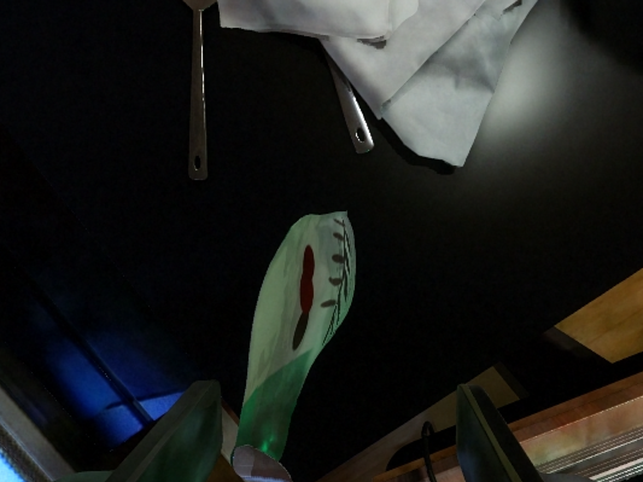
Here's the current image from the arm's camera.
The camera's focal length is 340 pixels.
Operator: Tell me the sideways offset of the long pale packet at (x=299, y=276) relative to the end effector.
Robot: 2.8 cm to the left
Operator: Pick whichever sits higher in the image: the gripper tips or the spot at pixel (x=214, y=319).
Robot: the spot at pixel (x=214, y=319)
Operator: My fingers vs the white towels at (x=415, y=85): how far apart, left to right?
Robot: 5.7 cm to the right
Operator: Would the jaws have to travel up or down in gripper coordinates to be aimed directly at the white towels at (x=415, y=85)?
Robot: up
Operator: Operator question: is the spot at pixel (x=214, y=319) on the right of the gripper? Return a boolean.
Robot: false
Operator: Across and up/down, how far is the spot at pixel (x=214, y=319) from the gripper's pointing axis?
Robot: 14.9 cm to the left and 6.5 cm down
